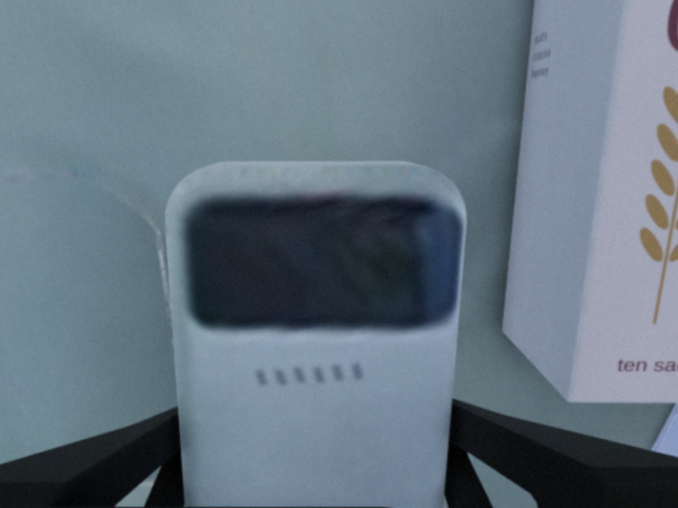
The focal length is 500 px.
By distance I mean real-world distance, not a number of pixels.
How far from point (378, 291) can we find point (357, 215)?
0.060 ft

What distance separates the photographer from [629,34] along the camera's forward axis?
0.517 ft

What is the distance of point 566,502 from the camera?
0.266ft

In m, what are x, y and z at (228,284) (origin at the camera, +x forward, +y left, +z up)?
(0.113, 0.026, -0.007)

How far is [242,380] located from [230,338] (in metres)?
0.011

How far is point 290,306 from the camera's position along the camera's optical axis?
4.54 inches

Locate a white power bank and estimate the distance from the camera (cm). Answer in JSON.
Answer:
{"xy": [311, 349], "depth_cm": 11.8}

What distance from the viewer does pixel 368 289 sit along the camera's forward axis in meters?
0.116

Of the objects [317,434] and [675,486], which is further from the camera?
[317,434]

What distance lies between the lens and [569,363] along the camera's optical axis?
0.610 ft

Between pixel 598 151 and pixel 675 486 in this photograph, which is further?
pixel 598 151

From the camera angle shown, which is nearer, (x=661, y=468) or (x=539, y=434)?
(x=661, y=468)

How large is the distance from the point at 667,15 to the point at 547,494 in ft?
0.477

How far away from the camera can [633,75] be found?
0.527ft

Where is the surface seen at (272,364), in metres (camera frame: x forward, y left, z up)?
(0.119, 0.016, -0.027)

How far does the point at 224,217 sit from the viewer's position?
109 millimetres

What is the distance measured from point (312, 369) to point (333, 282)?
2.2 cm

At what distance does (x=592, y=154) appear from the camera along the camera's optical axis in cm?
17.1
